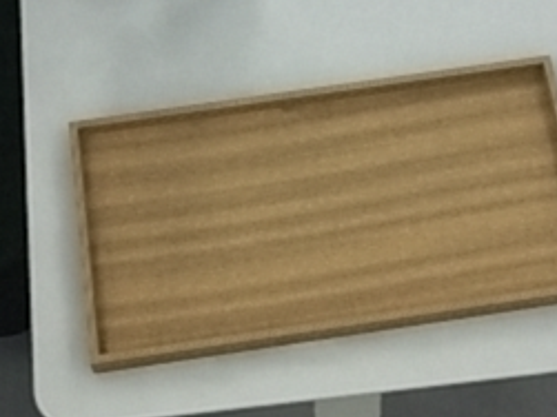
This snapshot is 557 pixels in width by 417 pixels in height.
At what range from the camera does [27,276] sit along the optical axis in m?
2.332

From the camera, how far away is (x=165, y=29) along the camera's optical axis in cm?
187.1

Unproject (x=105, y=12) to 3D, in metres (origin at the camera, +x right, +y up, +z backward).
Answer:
(-0.181, 0.206, -1.884)

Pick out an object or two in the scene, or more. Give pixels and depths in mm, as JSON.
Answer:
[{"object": "wooden tray", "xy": [291, 333], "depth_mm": 1686}]

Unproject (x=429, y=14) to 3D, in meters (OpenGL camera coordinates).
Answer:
(0.158, 0.203, -1.866)

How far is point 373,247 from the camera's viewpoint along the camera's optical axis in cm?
174.1

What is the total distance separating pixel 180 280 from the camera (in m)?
1.734

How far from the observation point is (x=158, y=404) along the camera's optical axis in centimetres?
168.8

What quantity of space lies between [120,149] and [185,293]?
0.172m

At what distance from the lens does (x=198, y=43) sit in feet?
6.109

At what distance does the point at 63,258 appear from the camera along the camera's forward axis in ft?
5.771

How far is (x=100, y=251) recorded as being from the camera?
5.746 feet
